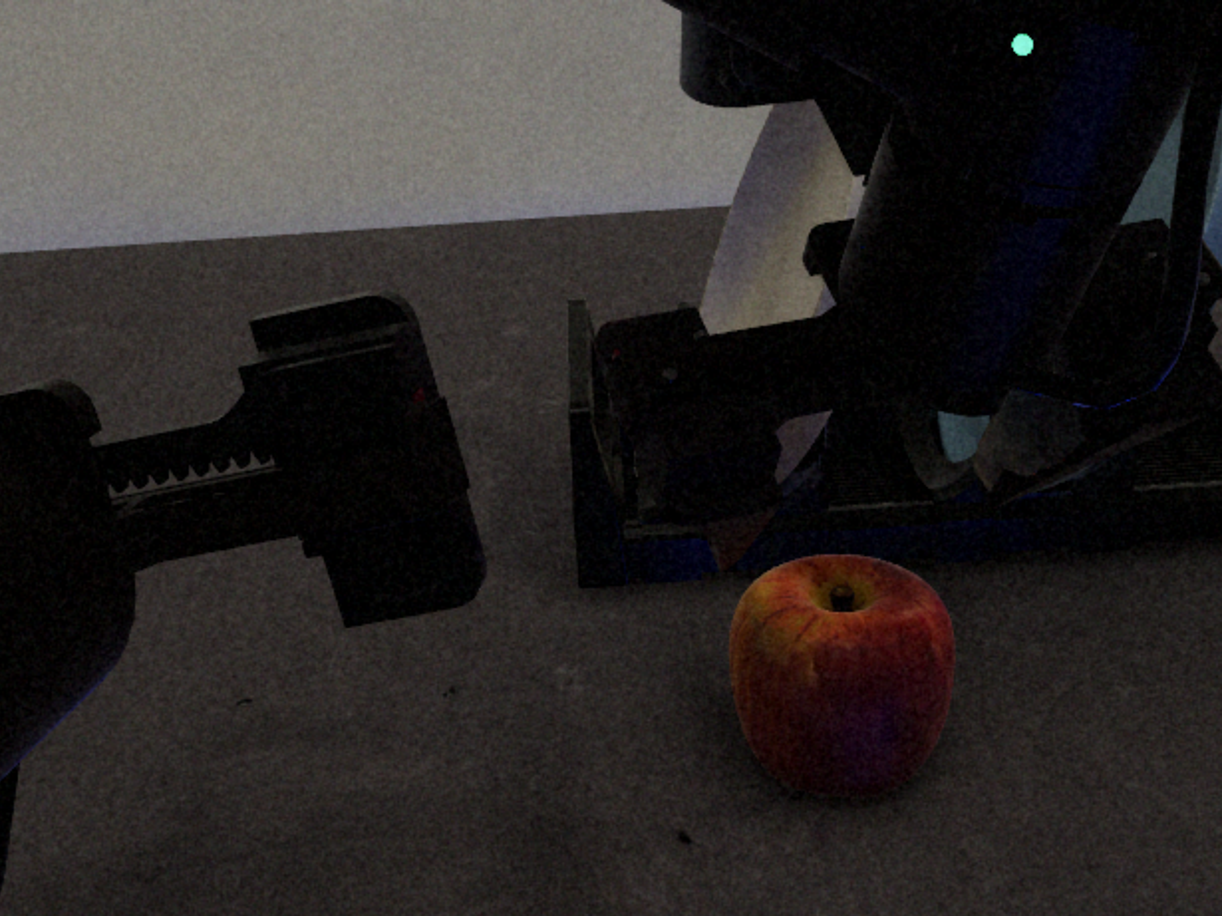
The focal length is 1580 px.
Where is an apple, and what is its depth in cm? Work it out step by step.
Location: (825, 692)
Endpoints: (842, 554), (842, 796)
Size in pixels = 796 - 554 = 242 px
True size: about 7.7 cm
Depth = focal length * true size / size in pixels = 1580 * 7.7 / 242 = 50.3 cm
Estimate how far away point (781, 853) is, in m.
0.481
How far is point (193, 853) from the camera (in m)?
0.488
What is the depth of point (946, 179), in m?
0.335
